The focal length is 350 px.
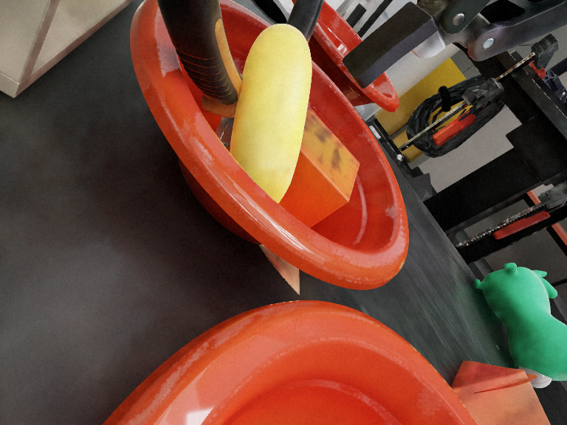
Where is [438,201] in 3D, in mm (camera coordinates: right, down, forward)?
(301, -22, 676)

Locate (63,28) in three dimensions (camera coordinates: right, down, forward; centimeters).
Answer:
(-9.9, -8.3, 15.7)

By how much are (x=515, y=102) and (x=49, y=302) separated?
718 millimetres

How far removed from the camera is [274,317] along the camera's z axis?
92 mm

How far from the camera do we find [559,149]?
1.797 feet

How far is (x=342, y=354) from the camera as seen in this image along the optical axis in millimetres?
111

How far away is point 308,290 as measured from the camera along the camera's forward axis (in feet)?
0.635

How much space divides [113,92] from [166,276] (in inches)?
3.81

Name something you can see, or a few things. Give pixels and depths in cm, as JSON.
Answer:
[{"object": "yellow banana", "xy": [254, 130], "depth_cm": 13.6}, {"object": "green toy", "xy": [506, 290], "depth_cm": 36.9}]

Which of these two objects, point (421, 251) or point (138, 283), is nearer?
point (138, 283)

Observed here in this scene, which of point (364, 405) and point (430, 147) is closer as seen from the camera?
point (364, 405)

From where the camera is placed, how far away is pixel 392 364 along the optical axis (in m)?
0.121

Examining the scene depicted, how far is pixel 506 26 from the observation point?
14.3cm

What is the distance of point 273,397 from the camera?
10.2cm

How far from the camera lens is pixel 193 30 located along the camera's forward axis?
3.95 inches

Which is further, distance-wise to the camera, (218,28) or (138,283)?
(138,283)

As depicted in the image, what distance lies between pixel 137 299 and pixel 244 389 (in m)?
0.065

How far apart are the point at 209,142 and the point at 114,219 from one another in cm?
5.3
